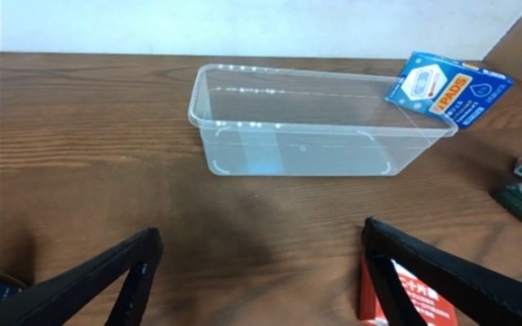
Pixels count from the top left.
The lateral offset of the spot at pixel (x=77, y=218) from the gripper fingertips is 0.200 m left.
The jaws are nearer to one of the spot at pixel (x=90, y=310) and the spot at pixel (x=188, y=279), namely the spot at pixel (x=188, y=279).
From the end effector fingertips to the clear plastic container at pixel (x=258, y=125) it is 0.128 m.
